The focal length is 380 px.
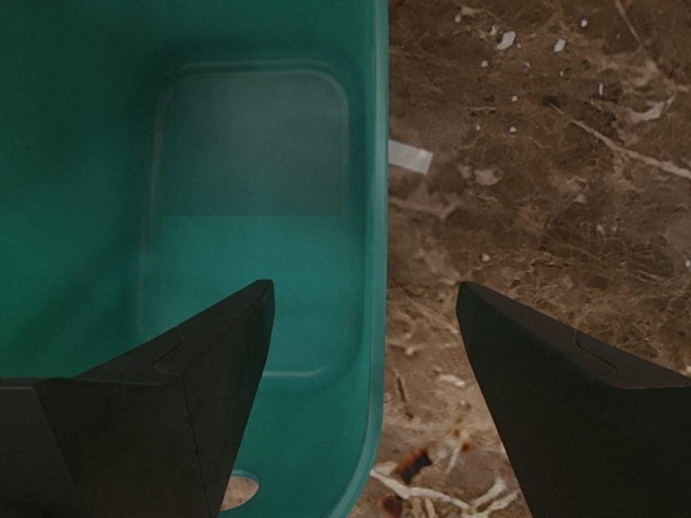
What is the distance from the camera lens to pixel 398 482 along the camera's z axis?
23.9cm

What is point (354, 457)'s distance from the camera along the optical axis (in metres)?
0.11

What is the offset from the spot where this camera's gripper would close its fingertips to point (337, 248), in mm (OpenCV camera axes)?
(-11, -18, 137)

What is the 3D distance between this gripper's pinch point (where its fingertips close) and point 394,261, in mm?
142

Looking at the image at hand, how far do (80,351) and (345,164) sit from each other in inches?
7.30

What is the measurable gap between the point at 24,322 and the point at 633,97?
364mm

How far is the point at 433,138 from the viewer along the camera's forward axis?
0.25m

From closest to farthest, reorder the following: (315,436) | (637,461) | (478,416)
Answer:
(637,461), (315,436), (478,416)

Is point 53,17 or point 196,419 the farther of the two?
point 53,17

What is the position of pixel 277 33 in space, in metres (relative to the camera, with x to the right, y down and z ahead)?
(-0.043, -0.141, 0.239)

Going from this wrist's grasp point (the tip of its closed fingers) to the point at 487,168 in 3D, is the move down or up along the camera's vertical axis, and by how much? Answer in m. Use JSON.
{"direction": "up", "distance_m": 0.070}

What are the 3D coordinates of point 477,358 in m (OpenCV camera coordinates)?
(0.032, 0.024, 0.094)

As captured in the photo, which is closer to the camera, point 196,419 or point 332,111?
point 196,419

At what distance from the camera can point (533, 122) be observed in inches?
9.77

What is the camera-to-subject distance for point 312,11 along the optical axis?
0.719 ft

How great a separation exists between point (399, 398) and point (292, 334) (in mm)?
79

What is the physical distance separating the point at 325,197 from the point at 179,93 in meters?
0.12

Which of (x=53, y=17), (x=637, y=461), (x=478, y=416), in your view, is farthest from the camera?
(x=478, y=416)

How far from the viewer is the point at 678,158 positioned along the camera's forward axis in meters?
0.24

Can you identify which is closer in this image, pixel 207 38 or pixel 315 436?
pixel 315 436

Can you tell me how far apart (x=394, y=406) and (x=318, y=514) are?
145 mm

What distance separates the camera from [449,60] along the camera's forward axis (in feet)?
0.83

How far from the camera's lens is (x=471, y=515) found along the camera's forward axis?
0.23 metres

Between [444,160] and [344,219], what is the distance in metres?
0.08

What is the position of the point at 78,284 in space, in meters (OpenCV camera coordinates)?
(-0.143, 0.014, 0.204)

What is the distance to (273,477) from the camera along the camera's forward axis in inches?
5.61

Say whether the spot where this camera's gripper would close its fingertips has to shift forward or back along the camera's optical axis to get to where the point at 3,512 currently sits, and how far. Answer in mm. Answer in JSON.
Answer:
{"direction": "back", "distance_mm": 71}
